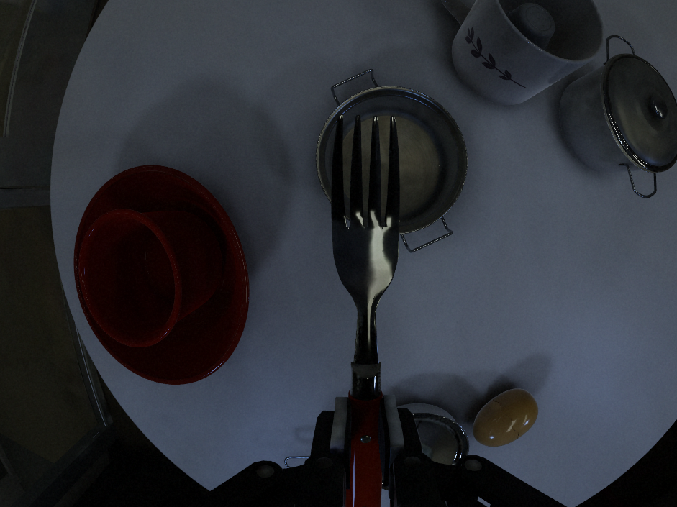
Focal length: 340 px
How much farther forward along the approach axis is the steel pot at (x=582, y=104) than the fingertips (inches)? Format: JSON

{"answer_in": 3.6}

Along the approach axis only, how far from the fingertips to the lid at (x=652, y=126) (inches)? Format: JSON

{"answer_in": 2.0}

How far is the steel pot at (x=582, y=104) from the tool's pointing line, up or down, in the wrist camera image (inches)? Format: JSON Use signs: + is down.

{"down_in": -6.8}

How far is the steel pot at (x=582, y=104) displaced sideways from the gripper fingers (inches)? Format: JSON Count right as positive.

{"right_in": 6.6}

